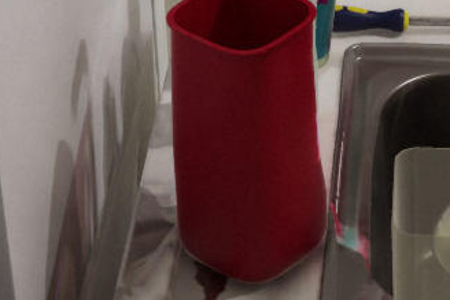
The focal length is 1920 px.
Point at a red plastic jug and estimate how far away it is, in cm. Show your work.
Location: (224, 125)
Endpoints: (171, 101), (315, 93)
Apparent span = sqrt((315 - 171)**2 + (101 - 93)**2) = 144 px
Actual span ~ 10.8 cm
Depth = focal length * actual span / apparent span = 1920 * 10.8 / 144 = 144.0 cm
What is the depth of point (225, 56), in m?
1.38
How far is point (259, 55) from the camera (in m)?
1.38
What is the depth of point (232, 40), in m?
1.49
